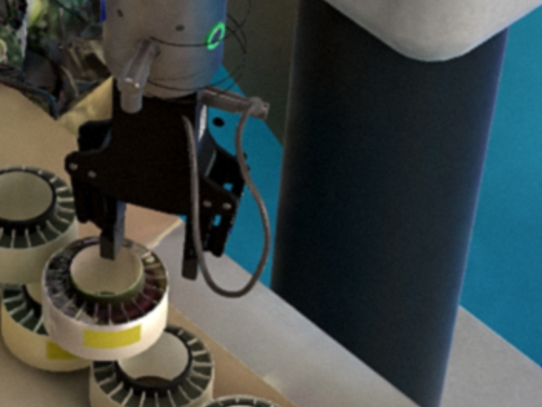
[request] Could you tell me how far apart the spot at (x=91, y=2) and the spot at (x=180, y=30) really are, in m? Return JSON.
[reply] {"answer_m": 1.06}
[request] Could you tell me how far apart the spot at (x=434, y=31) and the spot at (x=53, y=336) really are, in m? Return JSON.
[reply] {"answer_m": 0.27}
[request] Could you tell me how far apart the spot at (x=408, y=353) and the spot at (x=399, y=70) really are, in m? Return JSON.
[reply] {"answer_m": 0.26}
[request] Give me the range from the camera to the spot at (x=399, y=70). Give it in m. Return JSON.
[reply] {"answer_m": 1.37}
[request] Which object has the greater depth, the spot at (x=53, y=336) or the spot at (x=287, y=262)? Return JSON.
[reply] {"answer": "spot at (x=287, y=262)"}
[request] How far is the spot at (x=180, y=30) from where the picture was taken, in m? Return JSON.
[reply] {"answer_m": 1.06}
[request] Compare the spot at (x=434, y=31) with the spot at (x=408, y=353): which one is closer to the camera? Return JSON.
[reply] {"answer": "spot at (x=434, y=31)"}
